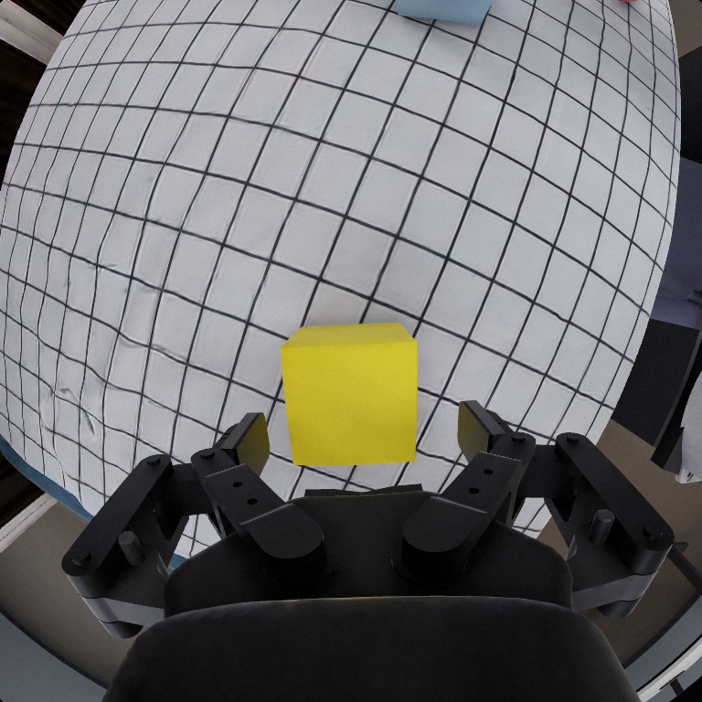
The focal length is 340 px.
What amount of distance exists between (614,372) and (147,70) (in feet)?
1.638

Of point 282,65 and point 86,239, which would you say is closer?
point 282,65

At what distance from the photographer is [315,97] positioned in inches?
7.92

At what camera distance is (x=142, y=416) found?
0.860ft

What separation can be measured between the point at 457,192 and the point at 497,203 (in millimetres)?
32

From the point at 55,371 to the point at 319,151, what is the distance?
0.319m

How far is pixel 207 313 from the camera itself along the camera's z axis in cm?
24.0

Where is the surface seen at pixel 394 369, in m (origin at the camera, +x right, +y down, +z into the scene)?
(0.022, 0.010, 0.174)

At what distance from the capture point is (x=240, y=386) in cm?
25.1

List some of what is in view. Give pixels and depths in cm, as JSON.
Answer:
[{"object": "yellow cube", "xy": [374, 415], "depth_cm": 17.9}]

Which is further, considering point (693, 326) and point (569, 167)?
point (693, 326)

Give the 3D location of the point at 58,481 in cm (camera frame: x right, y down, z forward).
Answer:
(-35.8, 15.9, 28.5)

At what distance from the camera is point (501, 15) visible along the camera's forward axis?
0.174 meters

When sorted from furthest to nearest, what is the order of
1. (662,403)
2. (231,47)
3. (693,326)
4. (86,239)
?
(693,326) → (662,403) → (86,239) → (231,47)

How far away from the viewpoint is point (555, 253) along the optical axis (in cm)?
22.3

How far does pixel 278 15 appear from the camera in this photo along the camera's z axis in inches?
7.13

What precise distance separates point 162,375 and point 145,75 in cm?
27.3

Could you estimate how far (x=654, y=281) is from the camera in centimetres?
22.3
